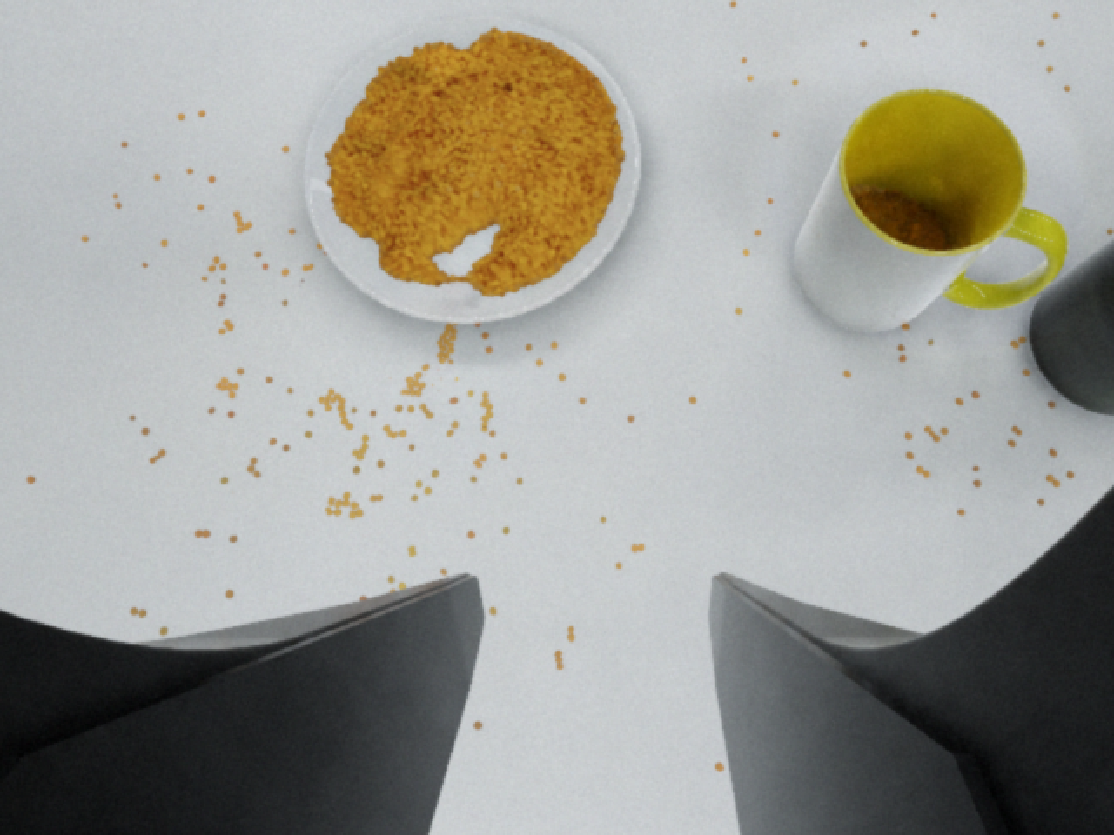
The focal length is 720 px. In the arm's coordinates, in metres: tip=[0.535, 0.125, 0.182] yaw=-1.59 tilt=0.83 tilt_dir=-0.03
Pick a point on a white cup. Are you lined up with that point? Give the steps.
White cup: pixel (876, 272)
Where the gripper would land if it went straight down: (620, 580)
Gap right in the picture ≈ 0.119 m
Gap up in the picture ≈ 0.139 m
Picture right, in the arm's axes = (cos(yaw), sin(yaw)) = (cos(-1.59), sin(-1.59)) = (-0.019, -1.000)
Picture up, in the arm's axes = (-sin(yaw), cos(yaw)) = (1.000, -0.019)
Move = gap right * picture right + gap up * picture up = 0.119 * (-0.019, -1.000) + 0.139 * (1.000, -0.019) = (0.137, -0.122) m
New position = tip + move = (0.535, 0.125) + (0.137, -0.122) = (0.672, 0.003) m
Length of the move = sqrt(0.137^2 + (-0.122)^2) = 0.183 m
Lined up (within 0.02 m)? 0.183 >= 0.02, so no
